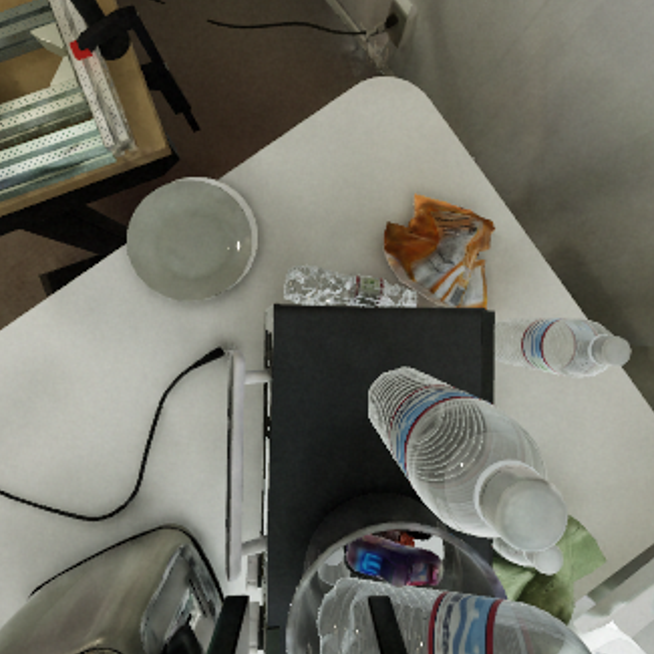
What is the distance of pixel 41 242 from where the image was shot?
1208 millimetres

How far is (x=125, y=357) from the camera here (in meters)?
0.521

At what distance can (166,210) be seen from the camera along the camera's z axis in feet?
1.663

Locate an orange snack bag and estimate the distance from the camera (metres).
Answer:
(415, 250), 0.488 metres

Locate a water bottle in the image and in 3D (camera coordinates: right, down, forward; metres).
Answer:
(540,335), at (0.234, 0.001, 0.428)

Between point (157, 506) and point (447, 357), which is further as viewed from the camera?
point (157, 506)

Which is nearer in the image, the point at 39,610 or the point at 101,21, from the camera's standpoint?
the point at 39,610

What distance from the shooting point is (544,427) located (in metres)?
0.567

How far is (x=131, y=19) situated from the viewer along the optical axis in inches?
18.83

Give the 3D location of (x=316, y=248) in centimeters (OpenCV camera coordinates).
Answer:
(-1.8, -12.3, 53.5)

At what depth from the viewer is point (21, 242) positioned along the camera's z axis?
47.36 inches

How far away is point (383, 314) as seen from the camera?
33.9 cm

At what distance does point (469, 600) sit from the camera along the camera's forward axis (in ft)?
0.834

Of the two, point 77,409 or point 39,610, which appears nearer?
point 39,610

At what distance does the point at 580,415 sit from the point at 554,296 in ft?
0.578

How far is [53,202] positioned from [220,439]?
0.510m

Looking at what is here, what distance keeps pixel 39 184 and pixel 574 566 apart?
0.898 meters

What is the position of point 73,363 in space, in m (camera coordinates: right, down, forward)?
(-0.364, 0.042, 0.516)

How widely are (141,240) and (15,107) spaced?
0.917 feet
